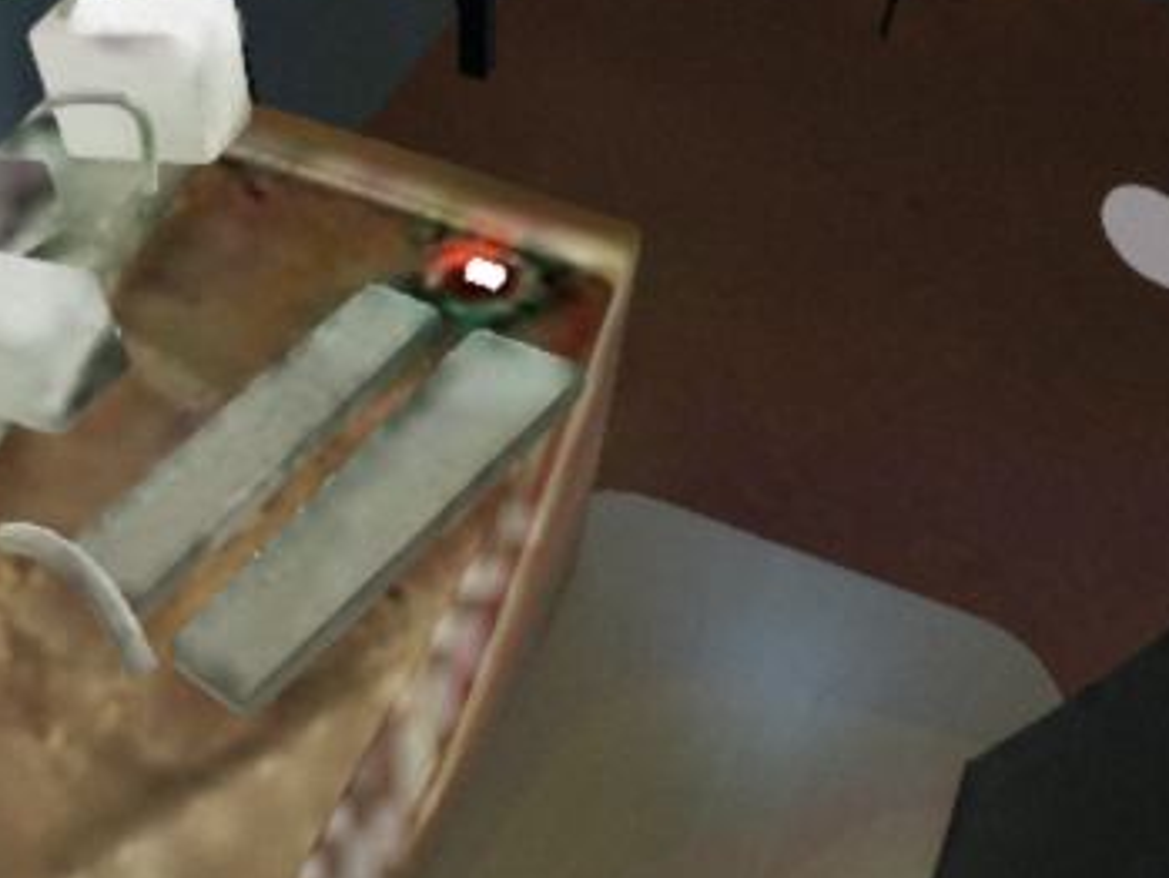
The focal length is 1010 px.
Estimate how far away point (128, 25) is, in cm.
34.7
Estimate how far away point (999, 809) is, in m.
0.485
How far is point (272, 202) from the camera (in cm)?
41.7
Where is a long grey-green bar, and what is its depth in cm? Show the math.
Position in the image: (299, 574)
Edge pixels: (335, 472), (418, 556)
Span in pixels = √((418 - 335)² + (556 - 472)²) = 118 px
Real span ≈ 3.8 cm
Depth = focal length × real span / span in pixels = 1010 × 3.8 / 118 = 32.5 cm
